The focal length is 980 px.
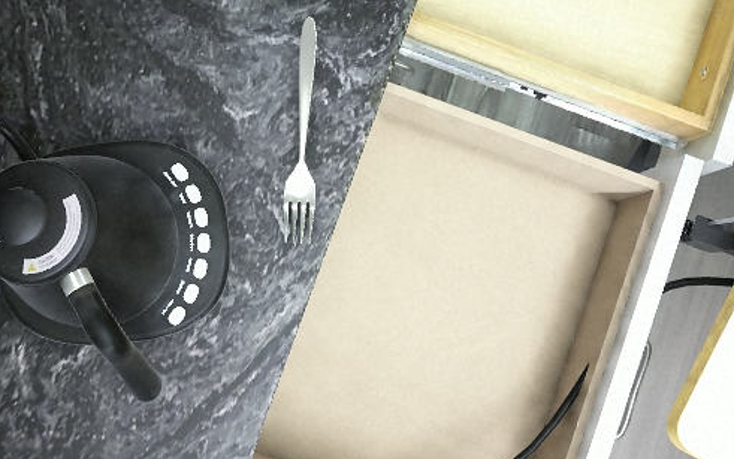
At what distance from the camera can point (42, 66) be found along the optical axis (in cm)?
82.4

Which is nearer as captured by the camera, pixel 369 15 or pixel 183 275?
pixel 183 275

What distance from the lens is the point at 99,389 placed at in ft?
2.640

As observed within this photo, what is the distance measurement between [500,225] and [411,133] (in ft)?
0.436

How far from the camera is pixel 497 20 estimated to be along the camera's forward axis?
1013mm

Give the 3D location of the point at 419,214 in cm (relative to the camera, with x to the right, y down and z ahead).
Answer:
(5.4, -1.6, 101.9)

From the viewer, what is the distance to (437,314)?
3.319ft

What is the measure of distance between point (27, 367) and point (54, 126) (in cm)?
20.2

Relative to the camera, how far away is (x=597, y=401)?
0.908 m

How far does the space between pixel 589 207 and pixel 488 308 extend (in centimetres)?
15.3

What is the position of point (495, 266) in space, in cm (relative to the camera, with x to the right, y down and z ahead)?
(13.4, 3.9, 102.1)

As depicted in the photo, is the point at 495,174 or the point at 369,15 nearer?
the point at 369,15

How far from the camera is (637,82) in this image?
1.020 m

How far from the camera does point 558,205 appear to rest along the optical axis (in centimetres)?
103.1

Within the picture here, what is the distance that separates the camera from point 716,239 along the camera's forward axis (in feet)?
2.931

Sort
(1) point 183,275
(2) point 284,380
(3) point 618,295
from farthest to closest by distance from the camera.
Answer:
(2) point 284,380 → (3) point 618,295 → (1) point 183,275

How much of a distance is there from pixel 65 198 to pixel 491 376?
1.751ft

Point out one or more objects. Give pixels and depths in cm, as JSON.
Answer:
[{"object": "black gooseneck kettle", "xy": [129, 277], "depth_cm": 69.5}, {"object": "silver fork", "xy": [299, 189], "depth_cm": 82.9}]
